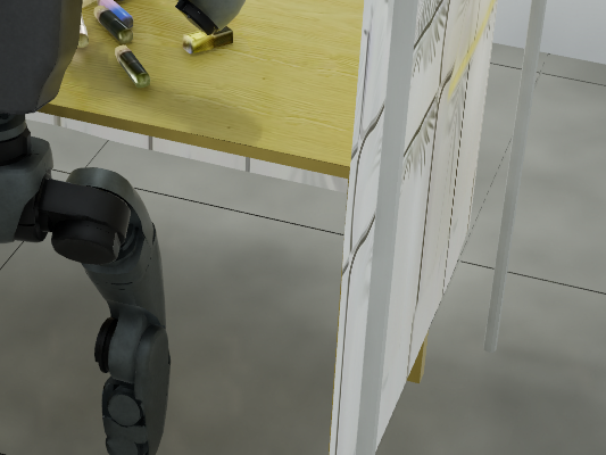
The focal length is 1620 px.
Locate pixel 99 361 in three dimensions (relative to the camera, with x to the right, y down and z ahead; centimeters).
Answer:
(-28.6, 18.8, 227.3)

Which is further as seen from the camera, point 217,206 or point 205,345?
point 217,206

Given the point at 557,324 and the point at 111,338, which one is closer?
the point at 111,338

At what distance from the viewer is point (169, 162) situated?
132.54 inches

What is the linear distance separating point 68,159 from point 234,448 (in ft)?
3.075

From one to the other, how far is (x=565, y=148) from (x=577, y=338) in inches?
26.03

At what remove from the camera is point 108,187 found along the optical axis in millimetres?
2027

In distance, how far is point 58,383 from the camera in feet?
9.100

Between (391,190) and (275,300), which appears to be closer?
(391,190)

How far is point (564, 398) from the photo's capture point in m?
2.800

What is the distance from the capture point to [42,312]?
293.4 cm

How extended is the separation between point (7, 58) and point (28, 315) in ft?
3.650

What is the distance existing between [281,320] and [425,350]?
0.961ft

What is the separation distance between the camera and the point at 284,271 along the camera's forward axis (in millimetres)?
3070

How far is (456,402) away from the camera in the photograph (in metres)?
2.780

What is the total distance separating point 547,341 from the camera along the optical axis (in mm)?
2928

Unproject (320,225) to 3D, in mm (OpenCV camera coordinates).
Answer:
(34, -3, 3200)
